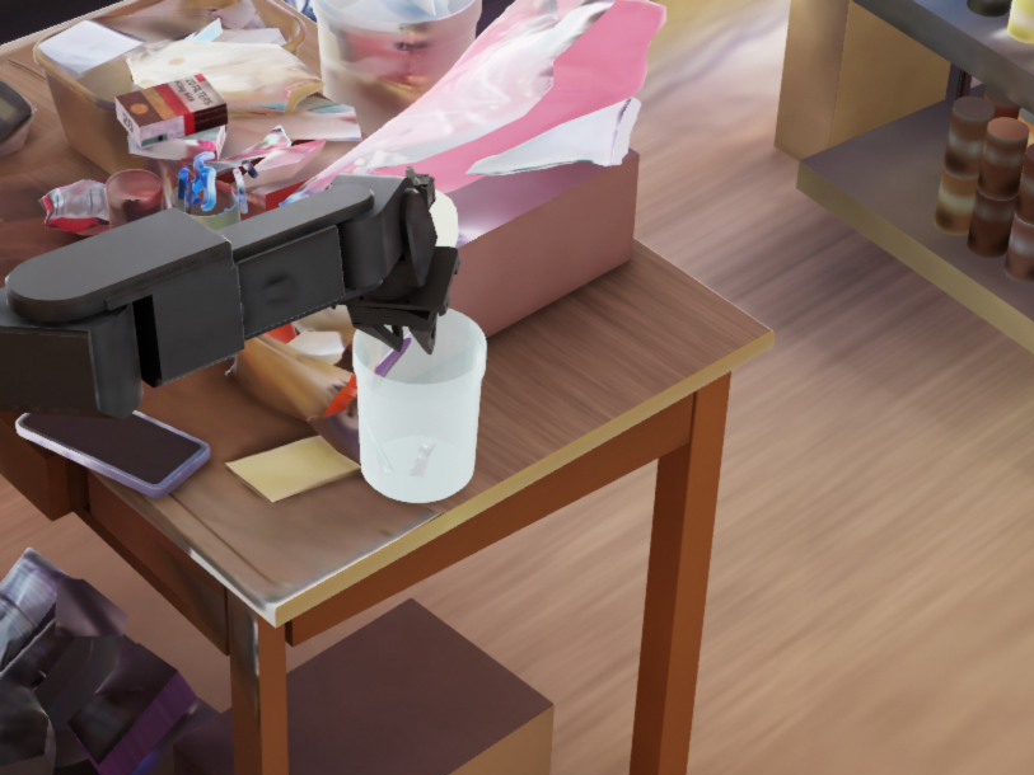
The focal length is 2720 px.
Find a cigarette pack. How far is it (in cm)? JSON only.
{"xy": [151, 120], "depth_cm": 252.5}
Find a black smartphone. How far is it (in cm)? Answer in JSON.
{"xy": [140, 450], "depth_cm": 243.0}
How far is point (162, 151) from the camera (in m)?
2.56
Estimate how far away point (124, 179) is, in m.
2.58
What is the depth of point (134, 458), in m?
2.42
